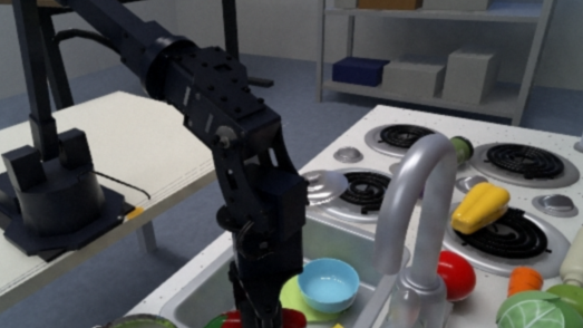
the blue bowl measured width: 0.075 m
the green cabbage at pixel (541, 320) depth (from camera): 0.325 m
viewer distance to the blue bowl: 0.545 m
